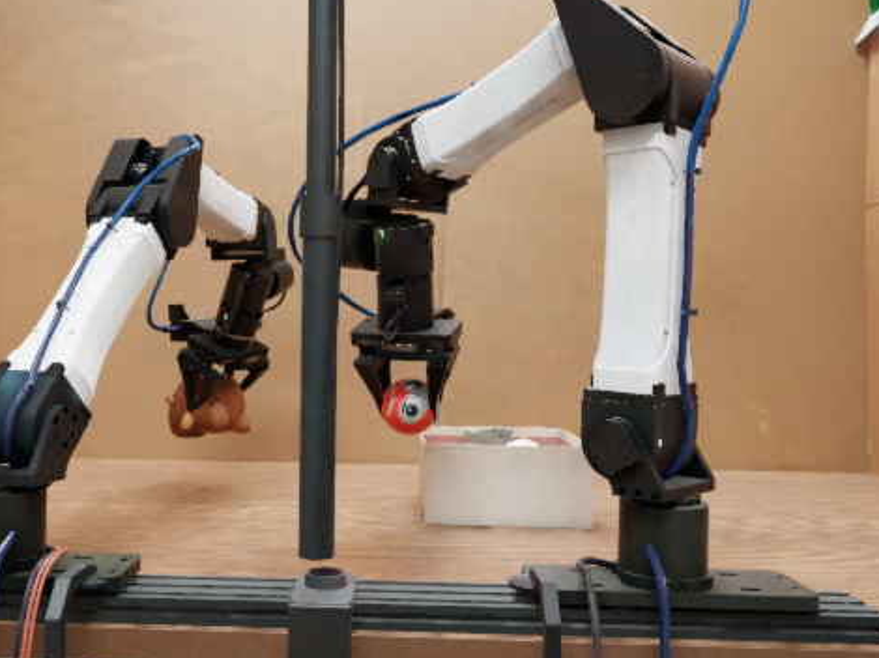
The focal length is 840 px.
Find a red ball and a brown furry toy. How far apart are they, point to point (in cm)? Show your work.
Red ball: pixel (410, 410), depth ≈ 84.7 cm
Brown furry toy: pixel (206, 419), depth ≈ 111.1 cm
Offset in the image plane ≈ 25.3 cm
Depth offset = 111.1 - 84.7 = 26.4 cm
Total distance = √(offset in the image plane² + depth offset²) = √(25.3² + 26.4²) = 36.6 cm
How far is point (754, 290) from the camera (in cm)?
137.8
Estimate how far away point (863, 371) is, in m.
1.370
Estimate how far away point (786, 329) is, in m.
1.375
